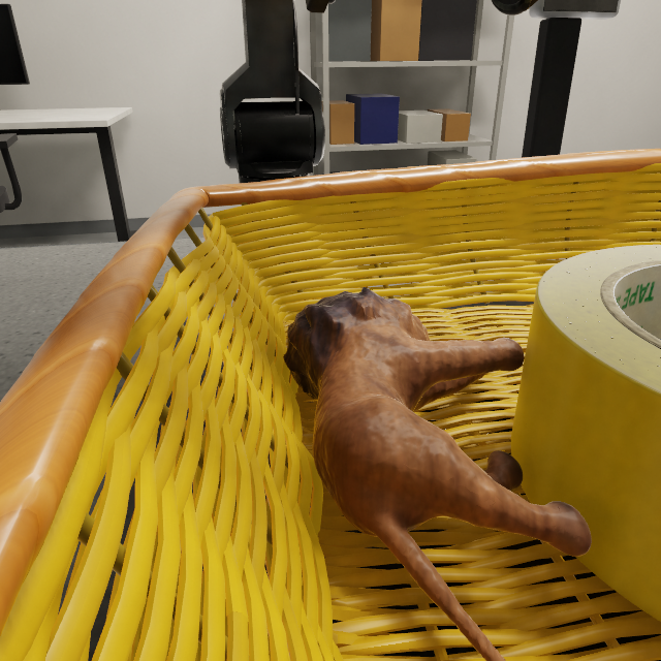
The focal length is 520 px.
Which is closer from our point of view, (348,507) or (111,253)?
(348,507)

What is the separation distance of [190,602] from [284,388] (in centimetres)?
9.4

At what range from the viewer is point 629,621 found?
3.98 inches

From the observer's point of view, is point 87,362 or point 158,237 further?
point 158,237

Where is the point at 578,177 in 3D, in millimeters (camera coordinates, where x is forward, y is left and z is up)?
(233, -110, 68)

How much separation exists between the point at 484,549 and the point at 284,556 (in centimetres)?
5.3

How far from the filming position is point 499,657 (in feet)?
0.287

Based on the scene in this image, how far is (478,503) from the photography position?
9.5 centimetres

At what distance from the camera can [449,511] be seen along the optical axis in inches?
3.86

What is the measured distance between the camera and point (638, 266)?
5.55 inches

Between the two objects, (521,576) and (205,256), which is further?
(205,256)

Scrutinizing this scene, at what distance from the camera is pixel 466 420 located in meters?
0.158

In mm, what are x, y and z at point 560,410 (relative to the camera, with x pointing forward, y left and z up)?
(110, -48, -17)

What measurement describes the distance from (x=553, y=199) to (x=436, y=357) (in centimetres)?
14.4

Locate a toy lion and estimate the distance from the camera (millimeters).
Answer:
[377, 429], 103 millimeters

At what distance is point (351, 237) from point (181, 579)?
17.8 centimetres

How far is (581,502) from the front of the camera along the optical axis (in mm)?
108

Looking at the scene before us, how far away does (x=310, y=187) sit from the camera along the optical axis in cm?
21.5
